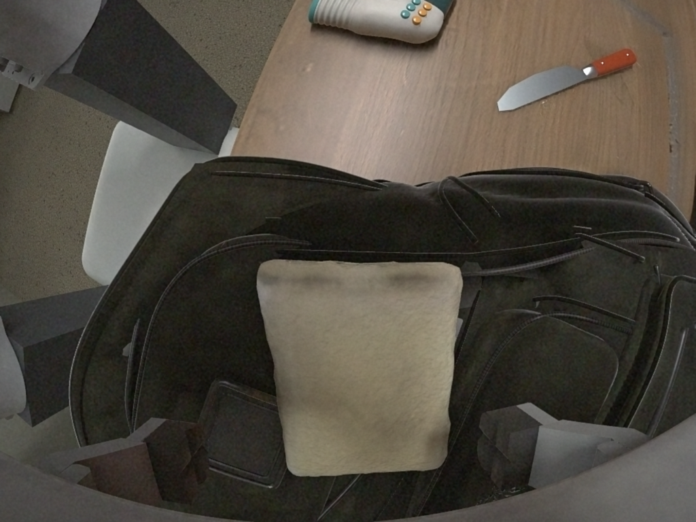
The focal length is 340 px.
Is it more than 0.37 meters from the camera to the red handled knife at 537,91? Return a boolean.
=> false
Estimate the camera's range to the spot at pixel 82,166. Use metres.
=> 1.141 meters
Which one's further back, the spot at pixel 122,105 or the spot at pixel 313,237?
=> the spot at pixel 122,105
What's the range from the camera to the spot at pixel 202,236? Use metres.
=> 0.144 meters
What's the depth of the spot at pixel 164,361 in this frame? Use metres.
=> 0.134 meters
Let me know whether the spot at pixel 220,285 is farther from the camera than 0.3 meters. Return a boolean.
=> false
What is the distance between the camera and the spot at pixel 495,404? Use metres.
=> 0.140 meters
